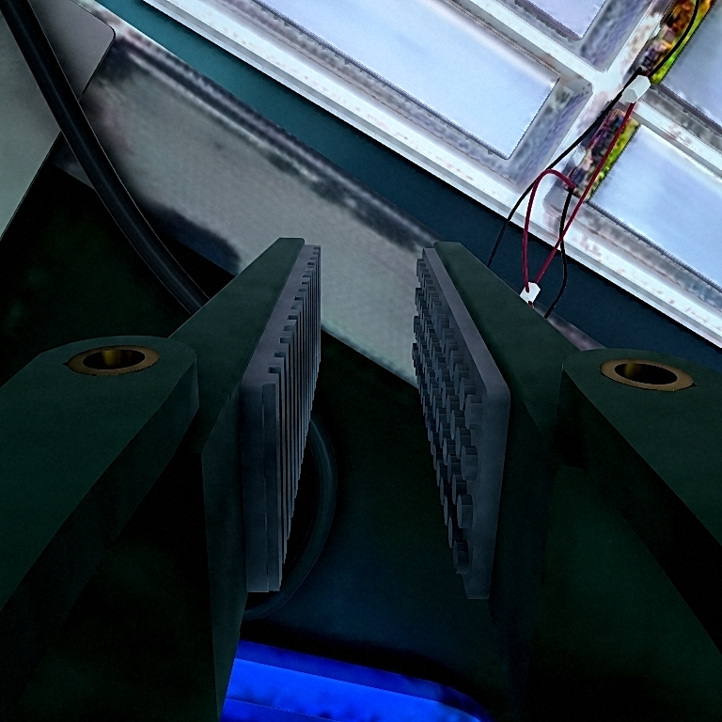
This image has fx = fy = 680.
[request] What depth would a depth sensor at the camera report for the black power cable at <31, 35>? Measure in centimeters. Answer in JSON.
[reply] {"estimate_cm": 16.5}
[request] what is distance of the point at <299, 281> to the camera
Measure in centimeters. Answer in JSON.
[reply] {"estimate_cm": 9.3}
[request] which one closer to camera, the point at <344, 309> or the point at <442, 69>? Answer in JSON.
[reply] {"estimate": "point at <442, 69>"}
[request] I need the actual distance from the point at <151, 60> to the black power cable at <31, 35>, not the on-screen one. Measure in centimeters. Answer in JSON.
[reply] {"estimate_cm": 2.9}
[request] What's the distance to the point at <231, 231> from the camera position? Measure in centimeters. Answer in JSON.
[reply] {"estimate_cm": 19.5}
